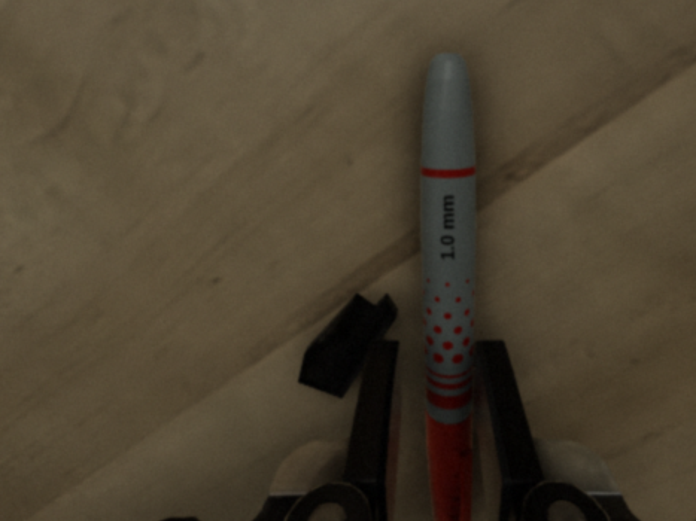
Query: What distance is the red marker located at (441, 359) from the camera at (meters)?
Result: 0.090 meters.
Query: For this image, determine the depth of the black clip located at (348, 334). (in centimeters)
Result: 10.1 centimeters.
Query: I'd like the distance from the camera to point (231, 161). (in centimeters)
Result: 9.5 centimeters.
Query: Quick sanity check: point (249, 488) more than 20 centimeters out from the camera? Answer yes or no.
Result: No.
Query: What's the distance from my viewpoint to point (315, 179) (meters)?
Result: 0.092 meters.
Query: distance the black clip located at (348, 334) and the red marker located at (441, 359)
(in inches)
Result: 1.0 inches.
